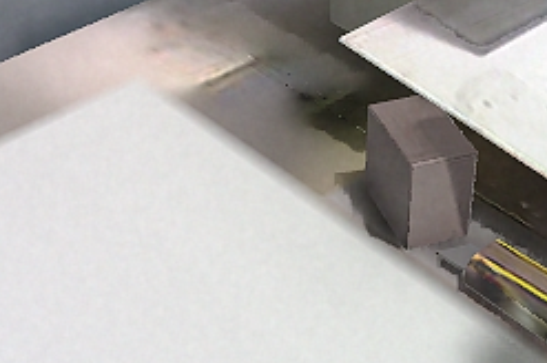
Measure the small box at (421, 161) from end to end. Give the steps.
True size ≈ 7.3 cm
Edge pixels: (421, 95), (421, 245)
Size in pixels = 245 - 95 = 150 px
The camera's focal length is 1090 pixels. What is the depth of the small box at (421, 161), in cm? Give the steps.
Distance = focal length × true size / size in pixels = 1090 × 7.3 / 150 = 53.0 cm
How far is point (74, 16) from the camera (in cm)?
119.0
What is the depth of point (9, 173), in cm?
59.2
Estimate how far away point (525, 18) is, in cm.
59.2
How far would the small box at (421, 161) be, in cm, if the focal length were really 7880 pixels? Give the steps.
Distance = focal length × true size / size in pixels = 7880 × 7.3 / 150 = 383.5 cm
